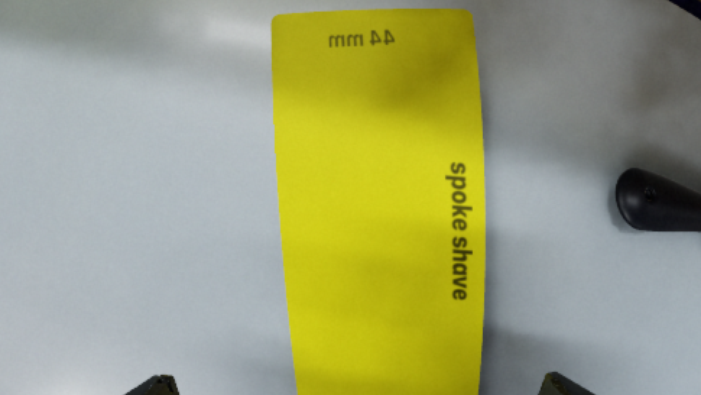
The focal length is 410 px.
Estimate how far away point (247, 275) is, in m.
0.147
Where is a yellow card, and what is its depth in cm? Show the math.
Location: (372, 115)
Edges: (283, 260), (485, 252)
Apparent size = sqrt((485 - 283)^2 + (260 - 252)^2) = 202 px
Physical size ≈ 7.5 cm
Depth = focal length * physical size / apparent size = 410 * 7.5 / 202 = 15.2 cm
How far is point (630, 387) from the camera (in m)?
0.156
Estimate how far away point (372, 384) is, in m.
0.149
